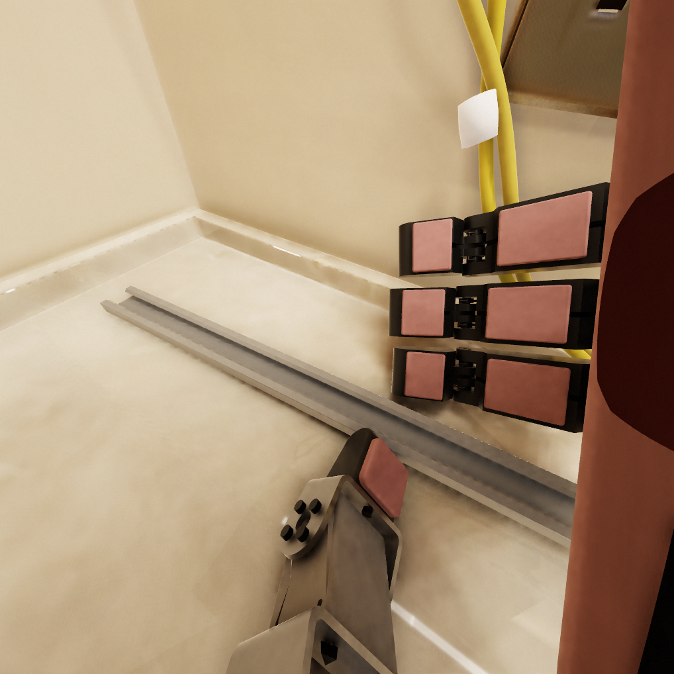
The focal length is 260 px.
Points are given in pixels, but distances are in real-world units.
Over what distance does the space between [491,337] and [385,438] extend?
2.69 inches

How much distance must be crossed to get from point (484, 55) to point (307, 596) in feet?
0.62

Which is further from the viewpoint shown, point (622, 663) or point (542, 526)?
point (542, 526)

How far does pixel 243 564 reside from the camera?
0.10 meters

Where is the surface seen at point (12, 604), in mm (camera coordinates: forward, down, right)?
(90, 92, -112)

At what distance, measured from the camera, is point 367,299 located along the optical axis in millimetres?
211

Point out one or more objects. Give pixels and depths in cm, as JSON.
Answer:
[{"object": "long grey trunking cover", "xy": [520, 480], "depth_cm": 11.8}]

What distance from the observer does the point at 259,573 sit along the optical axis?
99 mm

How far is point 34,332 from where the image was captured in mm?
174

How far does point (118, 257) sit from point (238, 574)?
0.24 meters

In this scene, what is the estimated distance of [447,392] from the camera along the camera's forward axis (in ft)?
0.45

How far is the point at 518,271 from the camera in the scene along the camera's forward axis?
119mm

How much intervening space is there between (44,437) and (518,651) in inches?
8.51

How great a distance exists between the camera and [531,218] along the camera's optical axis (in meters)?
0.11

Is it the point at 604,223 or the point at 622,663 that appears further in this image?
the point at 604,223

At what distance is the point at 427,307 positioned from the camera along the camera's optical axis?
0.13m

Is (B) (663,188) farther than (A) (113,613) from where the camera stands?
No

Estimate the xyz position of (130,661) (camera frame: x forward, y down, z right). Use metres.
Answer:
(0.083, 0.103, -0.065)
